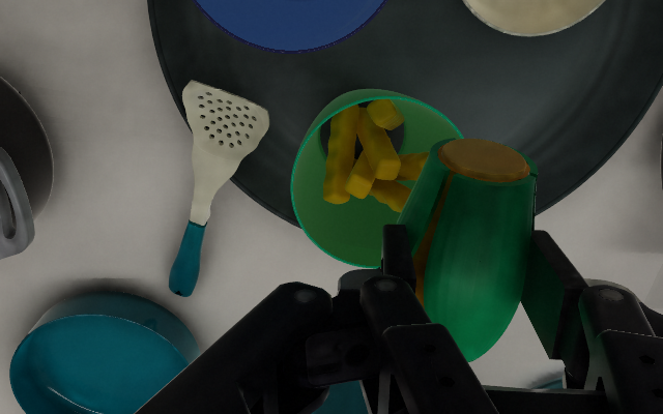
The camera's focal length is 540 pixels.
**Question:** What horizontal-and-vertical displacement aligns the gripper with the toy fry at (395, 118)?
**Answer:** Left 2 cm; up 2 cm

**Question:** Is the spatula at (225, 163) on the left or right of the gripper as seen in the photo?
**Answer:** Left

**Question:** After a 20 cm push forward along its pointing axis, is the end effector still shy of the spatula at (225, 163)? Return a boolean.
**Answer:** False

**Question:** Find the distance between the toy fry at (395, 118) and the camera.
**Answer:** Roughly 25 cm

